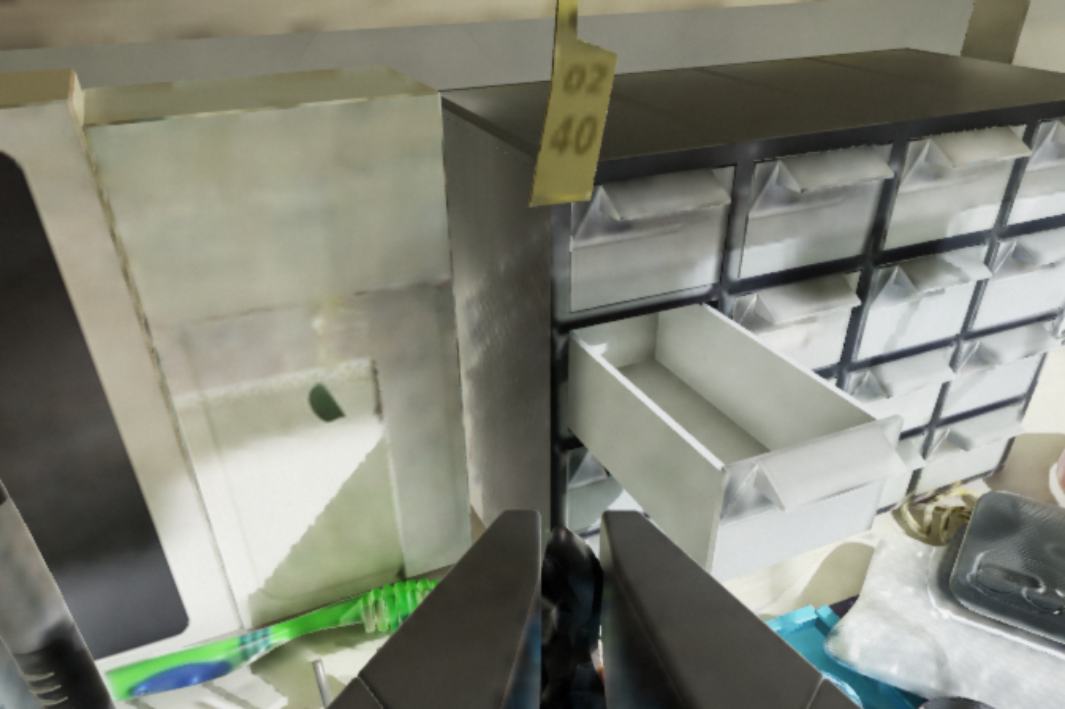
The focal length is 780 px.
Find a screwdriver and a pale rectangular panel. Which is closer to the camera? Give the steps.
Screwdriver: at (38, 640), depth ≈ 15.1 cm
Pale rectangular panel: at (253, 268), depth ≈ 20.4 cm
Compare the depths: 15.1 < 20.4
Closer to the camera: screwdriver
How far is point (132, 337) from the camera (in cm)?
20.1
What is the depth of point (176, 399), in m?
0.213
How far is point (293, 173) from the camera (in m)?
0.196
